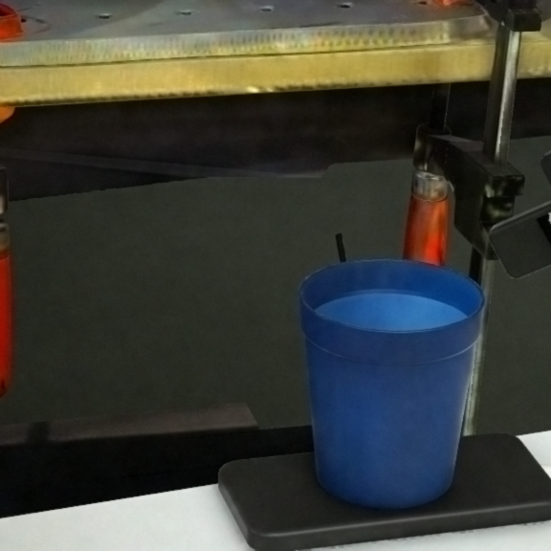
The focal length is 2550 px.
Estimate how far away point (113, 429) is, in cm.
226.2
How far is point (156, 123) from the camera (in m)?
1.277
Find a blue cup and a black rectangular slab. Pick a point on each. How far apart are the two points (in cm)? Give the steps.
Blue cup: at (362, 397), depth ≈ 101.9 cm
Black rectangular slab: at (301, 517), depth ≈ 103.5 cm
Offset across the image ≈ 5.5 cm
Depth offset = 103.5 − 101.9 = 1.6 cm
Distance = √(offset across the image² + depth offset²) = √(5.5² + 1.6²) = 5.7 cm
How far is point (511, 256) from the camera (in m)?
0.952
